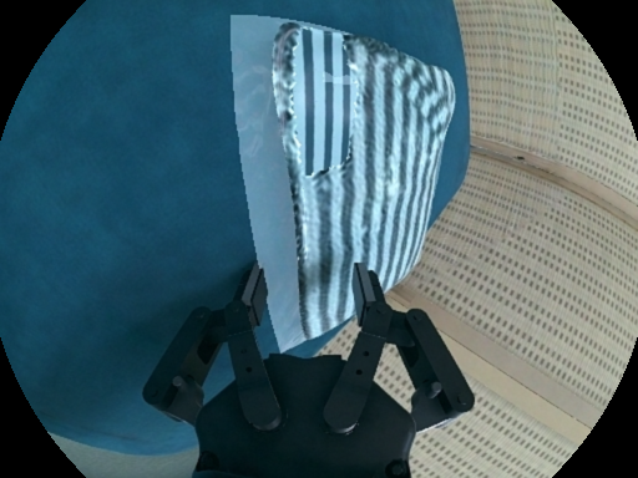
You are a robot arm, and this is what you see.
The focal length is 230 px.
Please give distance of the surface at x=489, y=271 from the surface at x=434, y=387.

Roughly 42.3 cm.

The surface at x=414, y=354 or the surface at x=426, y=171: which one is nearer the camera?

The surface at x=414, y=354.

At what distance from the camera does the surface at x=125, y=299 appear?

Roughly 9.6 cm.

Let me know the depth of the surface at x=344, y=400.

Roughly 6.3 cm.

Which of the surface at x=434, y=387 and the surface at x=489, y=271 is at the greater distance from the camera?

The surface at x=489, y=271.

